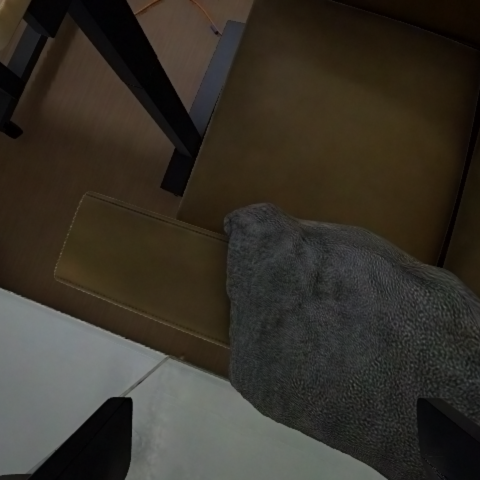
gripper has to go right for point (384,296)? Yes
how do i move the hand so it points straight at point (97,201), left/right and up/down
No need to be exact. Roughly 17 cm to the left and 11 cm up.
In the left-right direction, how far is point (96,210) from the fingers? No need to be exact. Approximately 17 cm to the left.
wrist cam: point (384,296) above or below the jaws' center line, how far
No need to be exact. Looks like 2 cm up.
